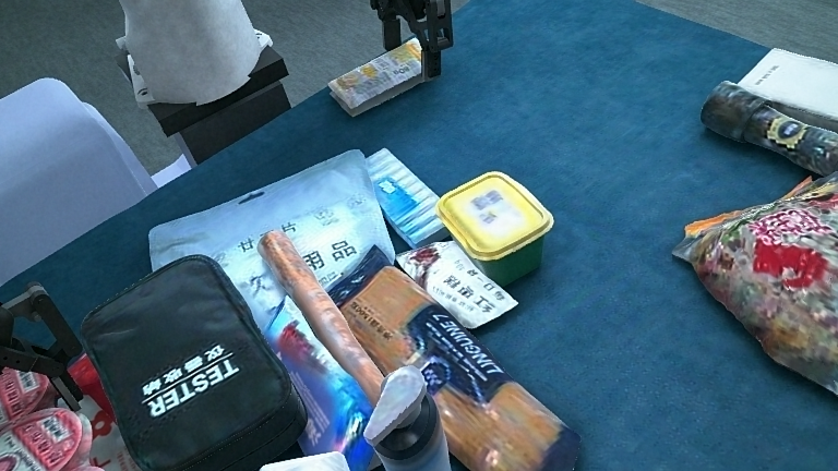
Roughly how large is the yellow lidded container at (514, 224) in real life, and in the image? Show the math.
Physical size ≈ 9.5 cm
Edge pixels: (466, 184), (536, 268)
Size in pixels = sqrt((536 - 466)^2 + (268 - 184)^2) = 109 px
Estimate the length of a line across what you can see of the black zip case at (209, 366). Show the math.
Physical size ≈ 12.3 cm
Edge pixels: (116, 424), (263, 334)
Size in pixels = sqrt((263 - 116)^2 + (424 - 334)^2) = 172 px
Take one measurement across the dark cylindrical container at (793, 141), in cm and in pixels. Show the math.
Physical size ≈ 3.2 cm
Edge pixels: (787, 157), (802, 123)
Size in pixels = sqrt((802 - 787)^2 + (157 - 123)^2) = 37 px
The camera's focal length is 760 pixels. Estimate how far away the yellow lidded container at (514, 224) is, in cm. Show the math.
Depth = focal length * physical size / size in pixels = 760 * 9.5 / 109 = 66.2 cm
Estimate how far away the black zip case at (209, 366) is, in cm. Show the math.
Depth = focal length * physical size / size in pixels = 760 * 12.3 / 172 = 54.3 cm
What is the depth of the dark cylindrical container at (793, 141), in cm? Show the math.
Depth = focal length * physical size / size in pixels = 760 * 3.2 / 37 = 65.7 cm
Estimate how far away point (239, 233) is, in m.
0.741
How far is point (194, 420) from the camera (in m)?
0.542
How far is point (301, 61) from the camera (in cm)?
243.5
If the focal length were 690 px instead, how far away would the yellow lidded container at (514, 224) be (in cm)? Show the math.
Depth = focal length * physical size / size in pixels = 690 * 9.5 / 109 = 60.1 cm
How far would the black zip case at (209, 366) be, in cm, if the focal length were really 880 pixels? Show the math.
Depth = focal length * physical size / size in pixels = 880 * 12.3 / 172 = 62.9 cm
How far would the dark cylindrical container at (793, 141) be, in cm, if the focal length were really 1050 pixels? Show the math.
Depth = focal length * physical size / size in pixels = 1050 * 3.2 / 37 = 90.8 cm
